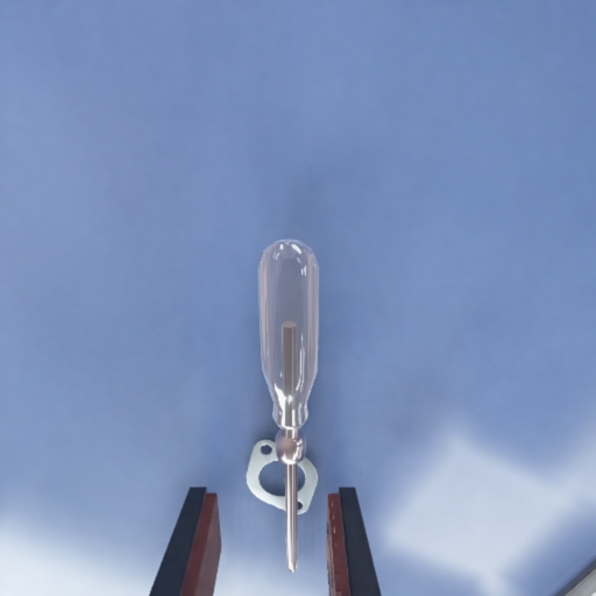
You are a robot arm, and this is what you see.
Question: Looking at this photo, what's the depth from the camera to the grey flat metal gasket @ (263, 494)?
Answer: 13.4 centimetres

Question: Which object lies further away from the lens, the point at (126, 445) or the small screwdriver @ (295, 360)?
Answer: the point at (126, 445)

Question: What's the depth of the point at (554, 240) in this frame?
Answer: 10.6 centimetres

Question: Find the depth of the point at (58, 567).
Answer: 14.8 centimetres

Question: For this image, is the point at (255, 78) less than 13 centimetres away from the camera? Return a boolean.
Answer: true

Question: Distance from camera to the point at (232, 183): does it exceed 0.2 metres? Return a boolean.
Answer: false

